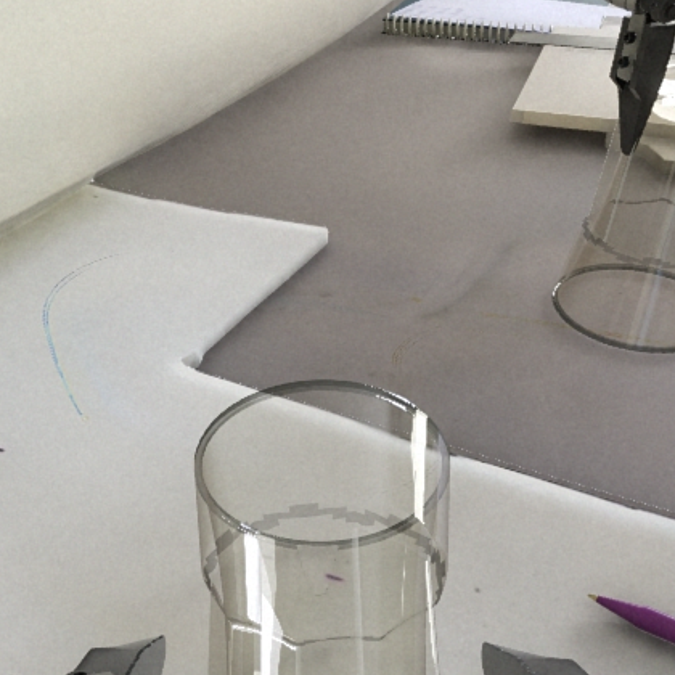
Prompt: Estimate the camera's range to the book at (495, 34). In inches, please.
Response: 35.3in

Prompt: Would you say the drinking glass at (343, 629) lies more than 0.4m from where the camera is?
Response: no

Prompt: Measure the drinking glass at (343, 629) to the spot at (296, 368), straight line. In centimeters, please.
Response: 23.1cm

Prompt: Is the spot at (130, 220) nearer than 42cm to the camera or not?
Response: no

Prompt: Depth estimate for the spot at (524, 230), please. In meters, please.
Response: 0.560m

